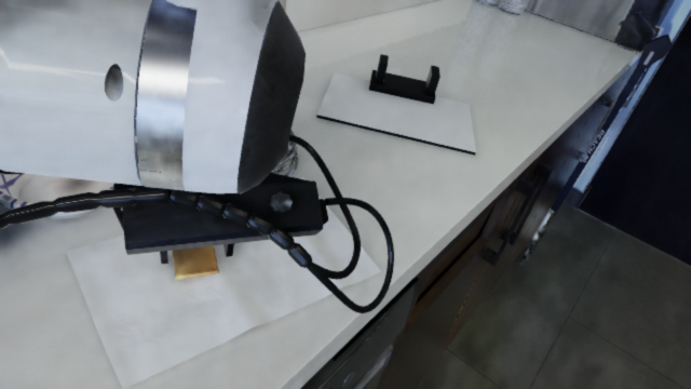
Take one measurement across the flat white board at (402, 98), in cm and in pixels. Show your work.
Real span ≈ 27.0 cm
Edges: (330, 81), (470, 114)
Apparent span = √((470 - 330)² + (114 - 81)²) = 144 px
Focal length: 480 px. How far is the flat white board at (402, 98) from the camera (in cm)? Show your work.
Distance from the camera = focal length × real span / apparent span = 480 × 27.0 / 144 = 90.0 cm
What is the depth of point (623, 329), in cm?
175.4
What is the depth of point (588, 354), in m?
1.629
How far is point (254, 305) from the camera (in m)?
0.471
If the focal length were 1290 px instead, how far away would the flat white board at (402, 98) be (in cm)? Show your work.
Distance from the camera = focal length × real span / apparent span = 1290 × 27.0 / 144 = 241.9 cm
